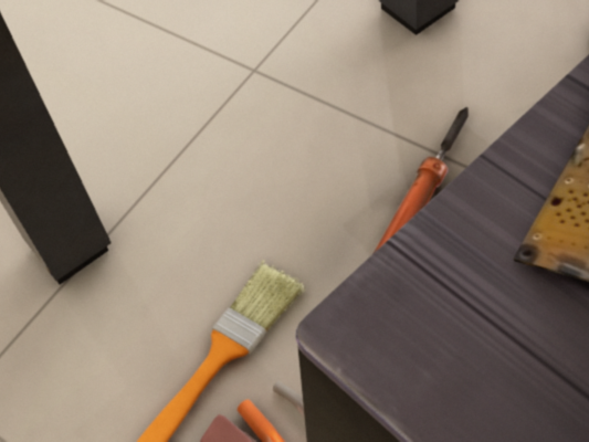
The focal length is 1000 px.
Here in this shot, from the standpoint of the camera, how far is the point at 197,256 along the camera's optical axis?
0.840m

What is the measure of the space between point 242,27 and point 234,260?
10.55 inches

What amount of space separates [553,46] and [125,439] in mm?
511

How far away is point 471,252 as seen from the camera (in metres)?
0.392

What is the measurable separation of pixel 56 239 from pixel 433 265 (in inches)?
18.66

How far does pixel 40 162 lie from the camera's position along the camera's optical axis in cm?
73.0

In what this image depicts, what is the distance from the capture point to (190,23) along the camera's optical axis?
0.995 metres

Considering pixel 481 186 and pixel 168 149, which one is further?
pixel 168 149

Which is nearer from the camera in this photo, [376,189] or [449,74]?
[376,189]

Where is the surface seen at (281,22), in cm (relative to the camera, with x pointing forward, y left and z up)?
(97.9, 1.3, 19.3)

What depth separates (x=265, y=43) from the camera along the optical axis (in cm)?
96.6

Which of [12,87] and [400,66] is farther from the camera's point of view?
[400,66]

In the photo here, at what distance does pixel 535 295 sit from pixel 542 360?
0.027 metres

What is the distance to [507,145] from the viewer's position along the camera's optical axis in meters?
0.419

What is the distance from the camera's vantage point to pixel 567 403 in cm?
35.4

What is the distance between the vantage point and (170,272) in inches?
32.87

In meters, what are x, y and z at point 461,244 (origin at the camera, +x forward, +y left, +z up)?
(0.394, -0.065, -0.009)
